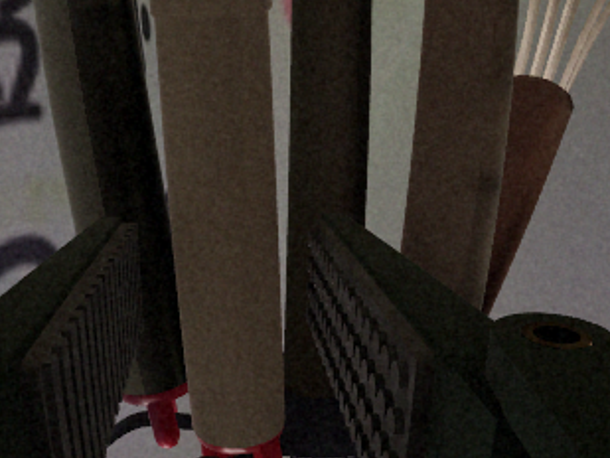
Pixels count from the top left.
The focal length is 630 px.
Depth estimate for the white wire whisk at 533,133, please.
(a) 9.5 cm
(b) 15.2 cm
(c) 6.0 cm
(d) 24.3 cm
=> (b)
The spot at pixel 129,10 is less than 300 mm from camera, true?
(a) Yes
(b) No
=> (a)
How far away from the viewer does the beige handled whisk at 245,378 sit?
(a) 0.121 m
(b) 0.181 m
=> (a)
